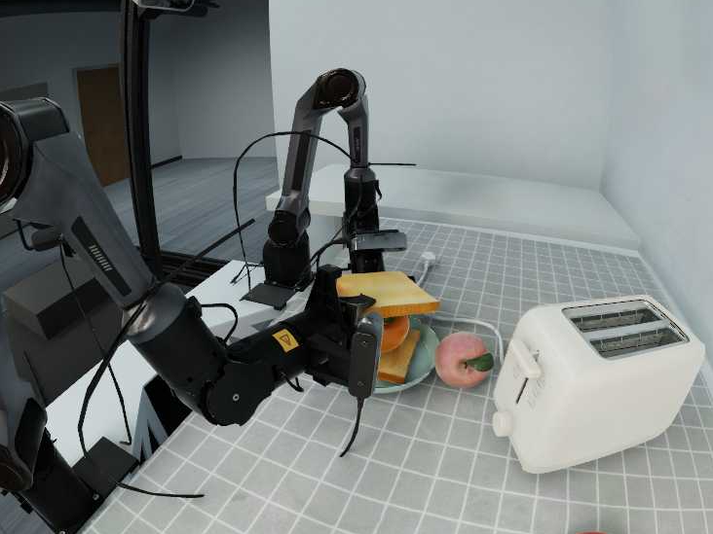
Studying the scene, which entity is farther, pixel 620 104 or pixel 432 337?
pixel 620 104

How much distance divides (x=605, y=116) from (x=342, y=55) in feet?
3.73

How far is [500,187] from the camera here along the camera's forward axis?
4.419ft

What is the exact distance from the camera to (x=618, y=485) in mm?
319

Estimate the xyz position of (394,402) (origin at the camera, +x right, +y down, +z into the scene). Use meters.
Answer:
(0.049, 0.177, 0.479)

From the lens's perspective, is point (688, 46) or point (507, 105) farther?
point (507, 105)

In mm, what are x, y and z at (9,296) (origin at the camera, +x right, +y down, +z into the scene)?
(-855, 69, 668)

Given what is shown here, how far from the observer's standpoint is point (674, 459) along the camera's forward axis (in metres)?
0.33

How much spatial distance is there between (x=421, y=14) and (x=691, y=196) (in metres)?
1.22

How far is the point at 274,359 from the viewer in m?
0.33

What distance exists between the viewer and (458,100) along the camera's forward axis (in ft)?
4.68

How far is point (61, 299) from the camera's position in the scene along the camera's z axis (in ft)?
2.18

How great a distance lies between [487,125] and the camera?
143.1 centimetres

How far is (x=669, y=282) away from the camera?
69.0 centimetres

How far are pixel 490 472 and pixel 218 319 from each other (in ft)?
1.71

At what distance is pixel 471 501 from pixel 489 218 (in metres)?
0.84

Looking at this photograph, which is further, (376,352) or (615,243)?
(615,243)
